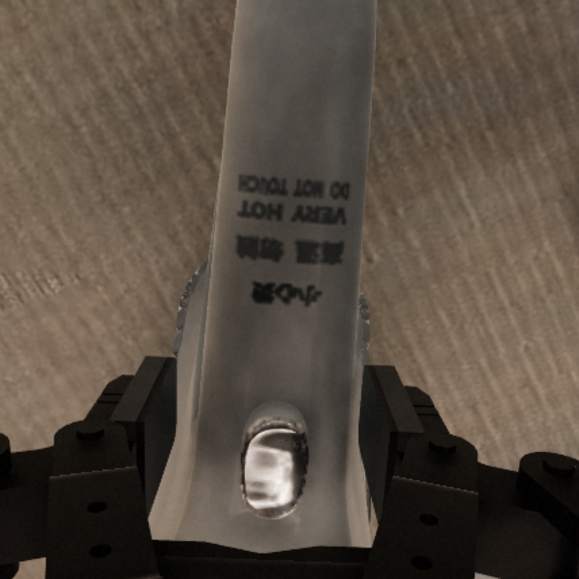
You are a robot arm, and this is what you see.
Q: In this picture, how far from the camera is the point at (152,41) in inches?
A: 9.1 inches
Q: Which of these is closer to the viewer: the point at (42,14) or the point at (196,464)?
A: The point at (196,464)
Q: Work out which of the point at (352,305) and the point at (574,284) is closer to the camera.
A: The point at (352,305)
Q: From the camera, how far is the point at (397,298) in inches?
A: 10.1 inches
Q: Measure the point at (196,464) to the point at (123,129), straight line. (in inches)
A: 5.8 inches
